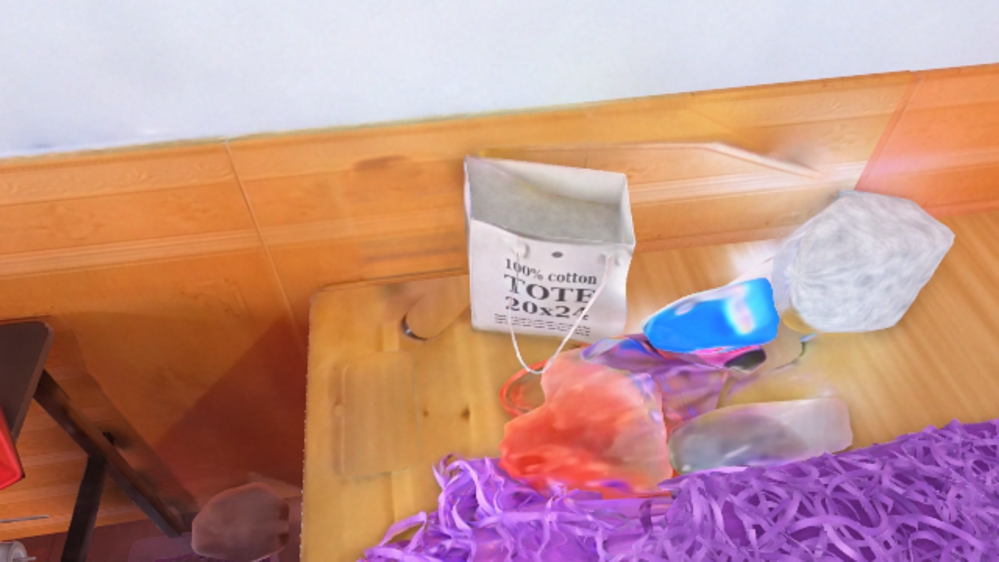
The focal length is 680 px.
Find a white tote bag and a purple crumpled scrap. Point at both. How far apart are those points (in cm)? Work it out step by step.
White tote bag: at (551, 263), depth ≈ 80.1 cm
Purple crumpled scrap: at (682, 400), depth ≈ 87.3 cm
Gap in the image plane ≈ 24.7 cm
Depth gap = 87.3 - 80.1 = 7.2 cm
Distance = sqrt(gap in the image plane^2 + depth gap^2) = sqrt(24.7^2 + 7.2^2) = 25.7 cm
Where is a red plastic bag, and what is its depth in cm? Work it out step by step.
Pixel: (592, 405)
Edge pixels: (507, 422), (664, 422)
Apparent size = 664 - 507 = 157 px
Real size ≈ 19.3 cm
Distance = focal length * real size / apparent size = 680 * 19.3 / 157 = 83.6 cm
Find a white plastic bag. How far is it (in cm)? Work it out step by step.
Pixel: (835, 266)
Edge pixels: (800, 226), (908, 307)
Apparent size = sqrt((908 - 800)^2 + (307 - 226)^2) = 135 px
Real size ≈ 18.9 cm
Distance = focal length * real size / apparent size = 680 * 18.9 / 135 = 95.2 cm
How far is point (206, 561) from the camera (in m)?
1.390
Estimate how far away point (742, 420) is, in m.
0.841
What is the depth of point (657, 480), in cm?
78.3
